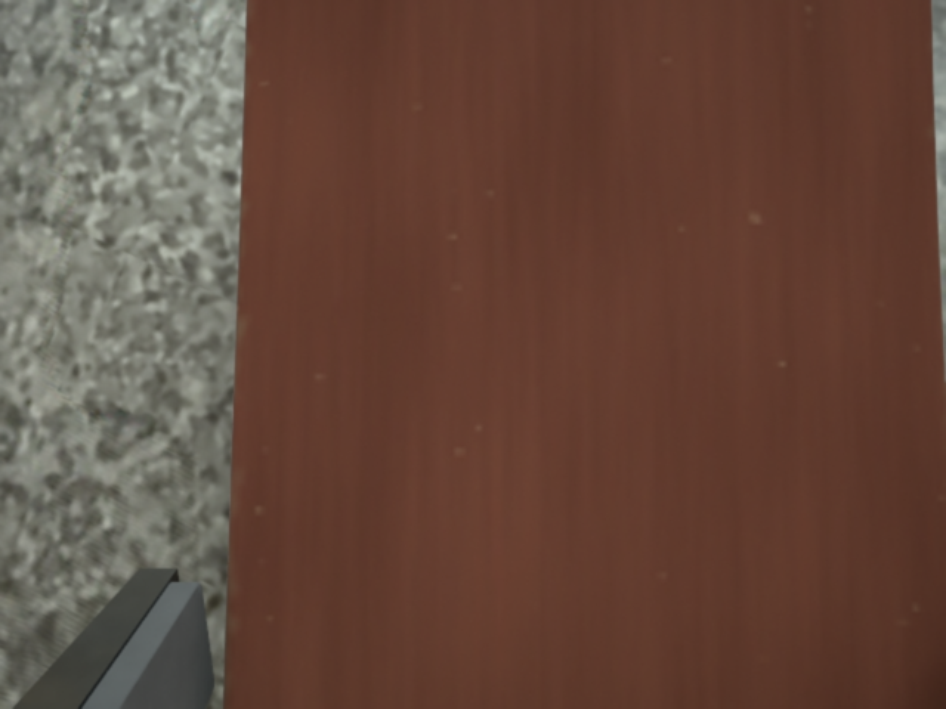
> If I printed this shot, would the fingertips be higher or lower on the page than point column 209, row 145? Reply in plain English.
In the shot, the fingertips appear lower than point column 209, row 145.
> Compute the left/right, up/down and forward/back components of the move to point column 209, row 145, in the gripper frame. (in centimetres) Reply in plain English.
The gripper should go 6.8 cm left, 5.2 cm up and 9.0 cm forward.
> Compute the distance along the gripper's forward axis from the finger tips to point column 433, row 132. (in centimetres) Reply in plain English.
Approx. 1.5 cm.
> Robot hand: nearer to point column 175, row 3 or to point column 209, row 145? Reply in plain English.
It's point column 209, row 145 that's closer.
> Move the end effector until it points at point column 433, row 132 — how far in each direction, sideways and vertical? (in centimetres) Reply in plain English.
About 1.5 cm left and 5.3 cm up.
